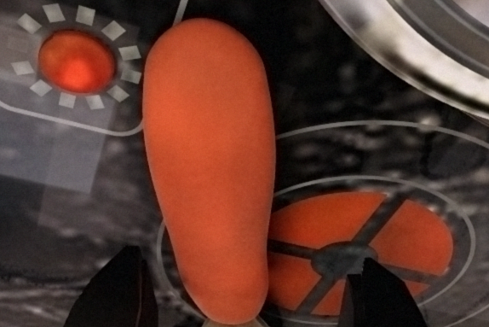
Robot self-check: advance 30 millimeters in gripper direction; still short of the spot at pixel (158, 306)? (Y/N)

N

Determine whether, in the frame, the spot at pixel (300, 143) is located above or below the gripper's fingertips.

Above

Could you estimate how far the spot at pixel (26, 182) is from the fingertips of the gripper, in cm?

Approximately 5.0 centimeters

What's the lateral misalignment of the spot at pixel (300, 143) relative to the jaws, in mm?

Right by 10 millimeters

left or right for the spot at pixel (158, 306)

Left

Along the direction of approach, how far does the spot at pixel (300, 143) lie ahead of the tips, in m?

Approximately 0.015 meters

